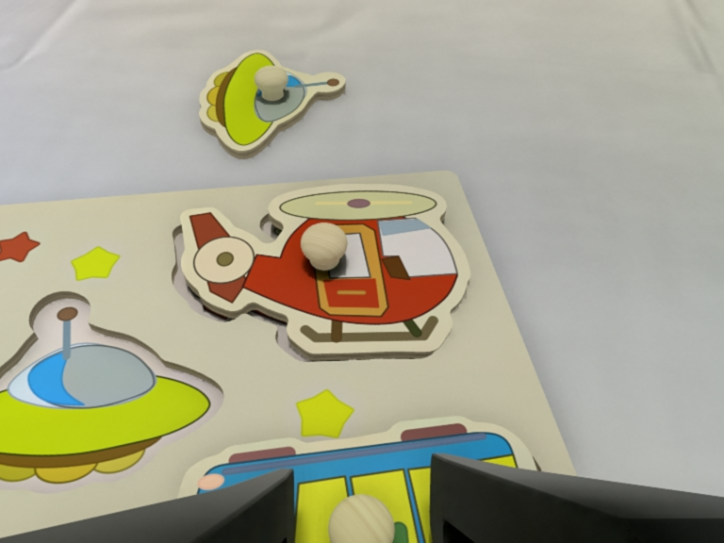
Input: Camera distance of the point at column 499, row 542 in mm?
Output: 73
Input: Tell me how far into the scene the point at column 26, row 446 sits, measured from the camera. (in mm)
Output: 139
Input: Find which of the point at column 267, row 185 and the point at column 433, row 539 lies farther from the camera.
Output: point at column 267, row 185
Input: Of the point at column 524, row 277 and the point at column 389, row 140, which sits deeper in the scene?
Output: point at column 389, row 140
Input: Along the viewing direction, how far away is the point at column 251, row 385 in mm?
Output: 148
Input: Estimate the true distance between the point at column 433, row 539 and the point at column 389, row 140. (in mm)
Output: 145
